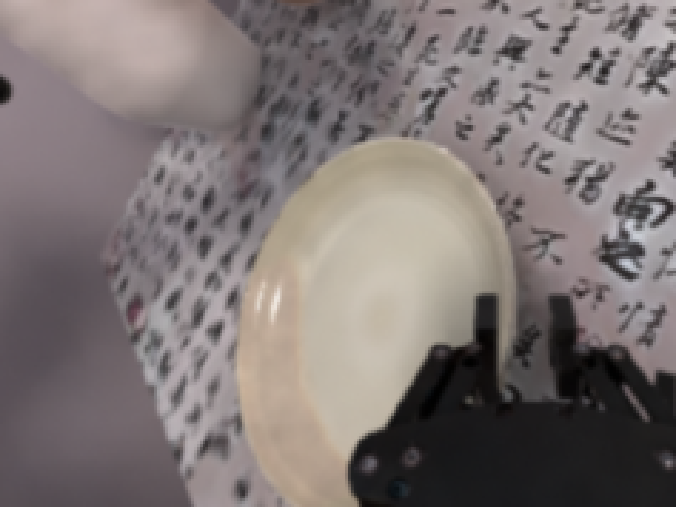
Query: From the camera, how far is the spot at pixel (x=369, y=428)?
Result: approximately 28.2 centimetres
Query: Okay, the spot at pixel (x=338, y=377) versus the spot at pixel (x=443, y=163): which one's closer to the camera?
Result: the spot at pixel (x=443, y=163)
Query: camera to the spot at pixel (x=241, y=337) longer than camera to the spot at pixel (x=152, y=95)? (Y/N)
Result: N
Query: please estimate depth for the spot at pixel (x=432, y=286)
Result: approximately 26.9 centimetres
Query: Give me the range from the camera to the spot at pixel (x=280, y=477).
Result: approximately 29.7 centimetres
